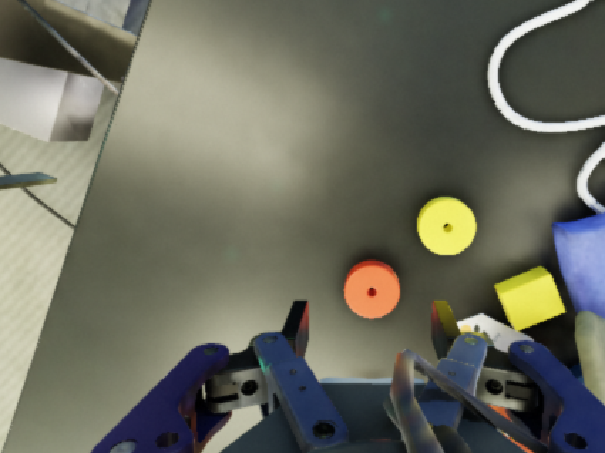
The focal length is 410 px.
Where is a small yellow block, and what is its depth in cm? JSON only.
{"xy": [518, 298], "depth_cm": 24.4}
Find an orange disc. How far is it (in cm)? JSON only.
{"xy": [383, 298], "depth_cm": 24.9}
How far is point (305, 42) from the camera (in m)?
0.239
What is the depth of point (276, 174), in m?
0.251
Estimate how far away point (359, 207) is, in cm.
25.3
